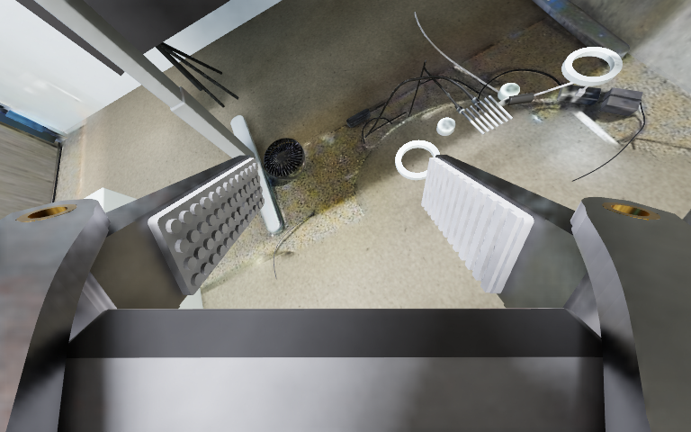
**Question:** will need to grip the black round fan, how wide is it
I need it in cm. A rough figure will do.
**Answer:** 18 cm.

